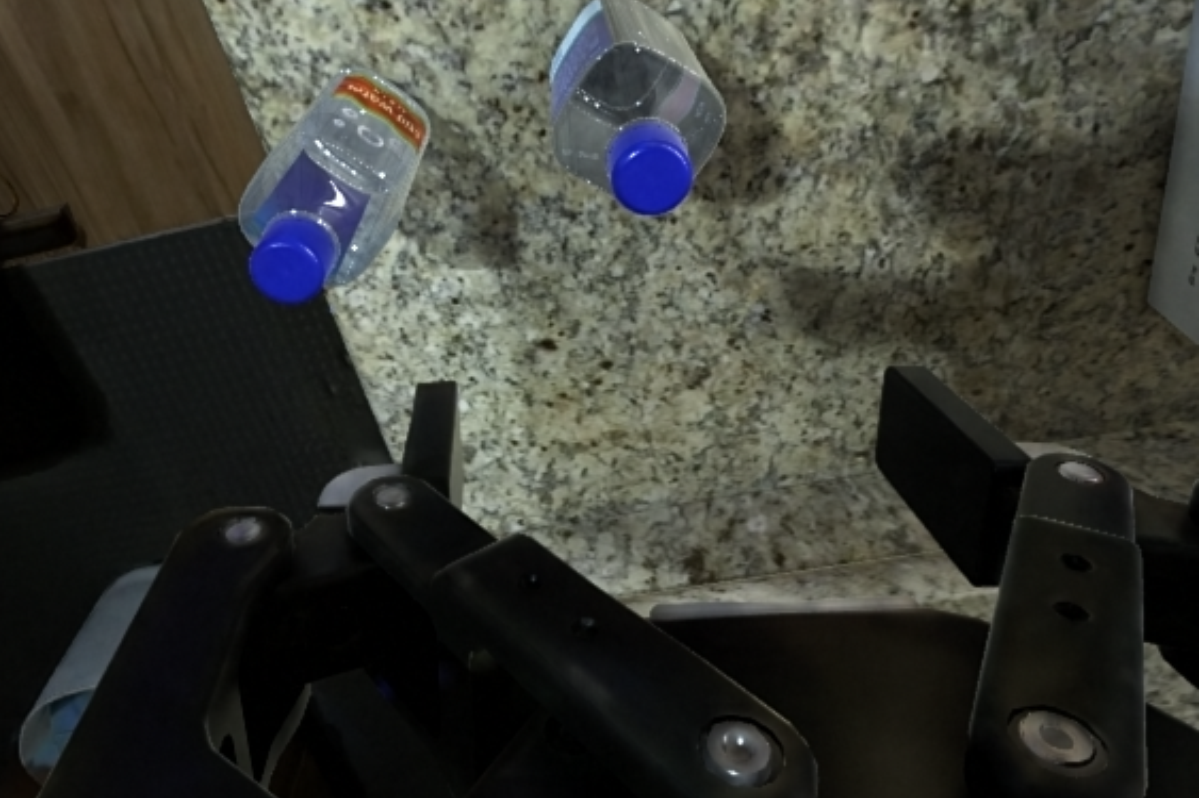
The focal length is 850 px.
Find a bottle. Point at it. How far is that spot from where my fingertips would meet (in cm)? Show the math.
Where the fingertips would meet: at (657, 394), depth: about 17.0 cm
Bottle: at (314, 175), depth: about 35.9 cm
Ahead = object depth - fingertip depth = 35.9 - 17.0 = 18.9 cm
Right of the fingertips: about -11.4 cm
Down from the fingertips: about -6.7 cm
Straight-line distance = sqrt(ahead^2 + right^2 + down^2) = sqrt(18.9^2 + (-11.4)^2 + (-6.7)^2) = 23.1 cm
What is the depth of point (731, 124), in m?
0.485
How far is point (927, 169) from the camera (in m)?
0.495
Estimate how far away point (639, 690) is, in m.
0.074
